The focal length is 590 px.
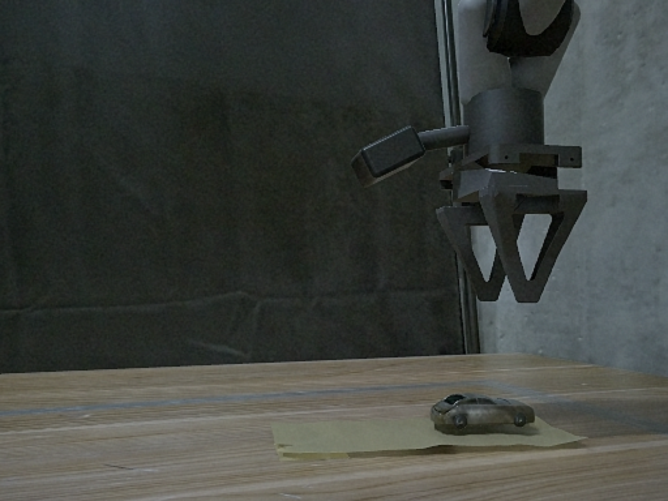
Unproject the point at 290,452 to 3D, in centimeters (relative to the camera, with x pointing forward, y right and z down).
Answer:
(36.2, -2.7, 12.5)

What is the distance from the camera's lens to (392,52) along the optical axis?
1.00 m

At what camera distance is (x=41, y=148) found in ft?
2.53

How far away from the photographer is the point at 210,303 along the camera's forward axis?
839mm

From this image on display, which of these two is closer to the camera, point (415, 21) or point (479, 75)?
point (479, 75)

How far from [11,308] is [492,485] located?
2.237 ft

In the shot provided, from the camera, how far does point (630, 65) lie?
768mm

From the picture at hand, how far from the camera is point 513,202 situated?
1.212 ft

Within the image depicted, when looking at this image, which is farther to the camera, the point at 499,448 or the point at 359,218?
the point at 359,218

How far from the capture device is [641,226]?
0.74 meters

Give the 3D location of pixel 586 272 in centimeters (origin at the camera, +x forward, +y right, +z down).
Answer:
(83.3, 35.9, 3.1)

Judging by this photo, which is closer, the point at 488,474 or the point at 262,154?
the point at 488,474

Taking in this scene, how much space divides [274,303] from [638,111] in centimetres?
55.8

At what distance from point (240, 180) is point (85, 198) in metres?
0.22

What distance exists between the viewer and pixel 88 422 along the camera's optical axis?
1.525ft

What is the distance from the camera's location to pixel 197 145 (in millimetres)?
851

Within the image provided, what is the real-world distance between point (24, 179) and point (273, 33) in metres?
0.42

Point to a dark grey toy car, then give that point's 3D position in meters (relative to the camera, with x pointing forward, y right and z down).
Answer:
(475, 405), at (0.407, 0.098, 0.107)
